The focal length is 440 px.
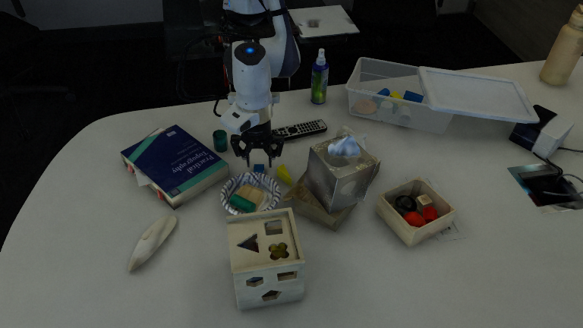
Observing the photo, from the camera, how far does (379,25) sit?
2450 millimetres

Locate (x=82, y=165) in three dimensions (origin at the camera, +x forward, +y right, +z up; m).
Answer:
(1.217, -0.585, -0.003)

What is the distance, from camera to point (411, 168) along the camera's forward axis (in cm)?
121.9

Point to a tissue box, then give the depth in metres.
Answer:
(348, 181), 0.968 metres

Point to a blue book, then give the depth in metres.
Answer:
[193, 166], 1.154 metres

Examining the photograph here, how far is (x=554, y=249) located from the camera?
1028 millimetres

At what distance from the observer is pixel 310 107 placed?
1420 mm

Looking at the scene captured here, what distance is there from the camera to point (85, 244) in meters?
1.025

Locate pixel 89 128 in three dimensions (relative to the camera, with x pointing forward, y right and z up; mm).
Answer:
(1332, -617, 108)

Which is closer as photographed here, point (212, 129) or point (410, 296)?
point (410, 296)

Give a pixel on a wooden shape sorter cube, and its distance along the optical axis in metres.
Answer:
(286, 280), 0.863 metres

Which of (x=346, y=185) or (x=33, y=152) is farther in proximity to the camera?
(x=33, y=152)

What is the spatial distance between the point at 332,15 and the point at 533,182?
2.833ft

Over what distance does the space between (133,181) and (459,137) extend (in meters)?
0.955

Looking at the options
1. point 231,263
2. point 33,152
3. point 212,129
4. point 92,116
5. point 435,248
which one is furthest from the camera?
point 92,116

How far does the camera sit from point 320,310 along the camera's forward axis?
0.911m

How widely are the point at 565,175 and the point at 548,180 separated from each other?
0.055 metres

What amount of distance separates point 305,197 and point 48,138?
1973 millimetres

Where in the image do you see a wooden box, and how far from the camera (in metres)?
(409, 236), 1.009 metres

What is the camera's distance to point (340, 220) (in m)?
1.052

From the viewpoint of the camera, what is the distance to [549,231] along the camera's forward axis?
42.00 inches
